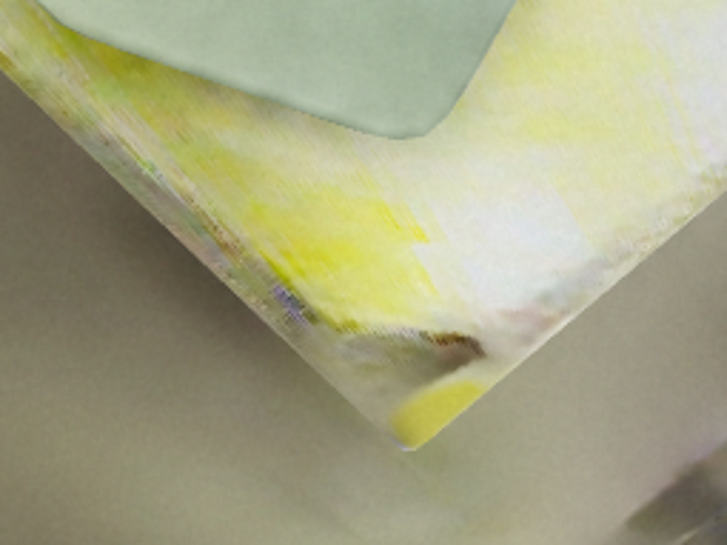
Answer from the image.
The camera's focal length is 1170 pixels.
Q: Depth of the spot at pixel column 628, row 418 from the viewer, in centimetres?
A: Its depth is about 155 cm.
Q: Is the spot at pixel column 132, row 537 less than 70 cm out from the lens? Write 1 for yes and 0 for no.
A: 0
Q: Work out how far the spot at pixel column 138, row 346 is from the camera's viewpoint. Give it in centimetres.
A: Roughly 116 cm.
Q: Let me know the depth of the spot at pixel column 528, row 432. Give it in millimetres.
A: 1486 mm from the camera.
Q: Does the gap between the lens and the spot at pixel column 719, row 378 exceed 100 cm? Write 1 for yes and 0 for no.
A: 1
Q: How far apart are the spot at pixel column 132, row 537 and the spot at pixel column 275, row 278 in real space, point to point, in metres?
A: About 1.14 m, straight-line.
